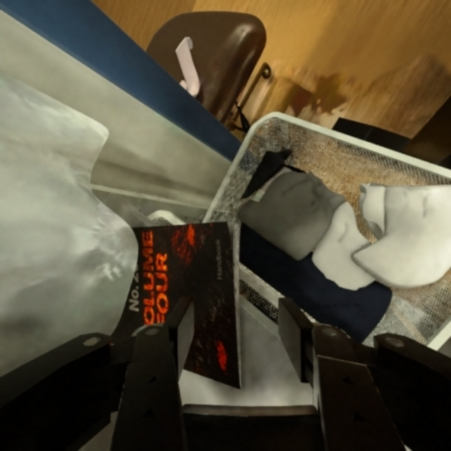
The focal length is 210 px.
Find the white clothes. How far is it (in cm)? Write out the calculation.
Position in the image: (414, 245)
Endpoints: (400, 288), (403, 185)
Span in pixels = sqrt((403 - 400)**2 + (288 - 185)**2) = 103 px
Actual span ~ 17.7 cm
Distance = focal length * actual span / span in pixels = 210 * 17.7 / 103 = 36.1 cm
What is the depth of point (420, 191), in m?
0.333
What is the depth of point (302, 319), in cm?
8.9
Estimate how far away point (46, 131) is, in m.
0.162
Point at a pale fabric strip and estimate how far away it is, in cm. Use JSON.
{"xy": [184, 44], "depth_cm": 74.4}
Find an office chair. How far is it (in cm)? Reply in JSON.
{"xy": [221, 59], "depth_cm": 67.4}
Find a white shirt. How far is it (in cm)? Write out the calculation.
Position in the image: (332, 256)
Endpoints: (329, 228), (361, 287)
Span in pixels = sqrt((361 - 329)**2 + (287 - 228)**2) = 67 px
Actual span ~ 13.1 cm
Distance = focal length * actual span / span in pixels = 210 * 13.1 / 67 = 41.1 cm
